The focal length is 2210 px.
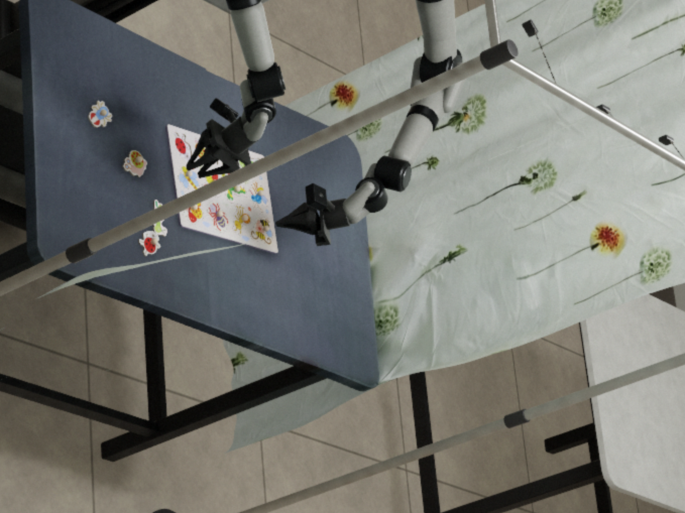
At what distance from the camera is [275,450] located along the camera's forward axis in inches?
219.13

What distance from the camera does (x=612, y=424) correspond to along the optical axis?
5.42m

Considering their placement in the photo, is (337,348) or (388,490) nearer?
(337,348)

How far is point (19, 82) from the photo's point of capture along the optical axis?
496.0 centimetres

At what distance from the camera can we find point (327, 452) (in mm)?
5733

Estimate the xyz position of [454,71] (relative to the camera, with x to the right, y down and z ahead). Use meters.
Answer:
(0.164, -0.272, 3.236)

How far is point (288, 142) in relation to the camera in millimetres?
4720

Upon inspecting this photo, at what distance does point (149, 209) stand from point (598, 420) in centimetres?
156.8

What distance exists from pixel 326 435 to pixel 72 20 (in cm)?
180.6

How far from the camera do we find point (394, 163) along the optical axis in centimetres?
439.8

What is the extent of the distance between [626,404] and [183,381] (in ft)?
3.63

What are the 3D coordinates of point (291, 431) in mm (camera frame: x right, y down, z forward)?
(-131, 448, 5641)

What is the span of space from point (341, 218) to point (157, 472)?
1079 mm

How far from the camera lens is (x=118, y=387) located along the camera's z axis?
5.18m

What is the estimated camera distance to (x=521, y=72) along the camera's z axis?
3.24m

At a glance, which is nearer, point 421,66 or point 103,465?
point 421,66

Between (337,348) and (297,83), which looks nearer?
(337,348)
